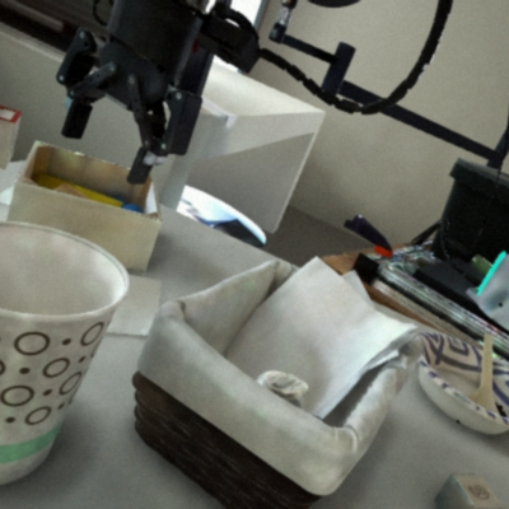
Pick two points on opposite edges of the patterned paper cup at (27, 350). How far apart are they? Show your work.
Physical size ~ 13.2 cm
Edges: (23, 222), (32, 470)
Apparent size = sqrt((32 - 23)**2 + (470 - 222)**2) = 248 px
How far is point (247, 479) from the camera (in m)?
0.282
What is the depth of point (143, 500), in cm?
27.8
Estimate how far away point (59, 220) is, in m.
0.462
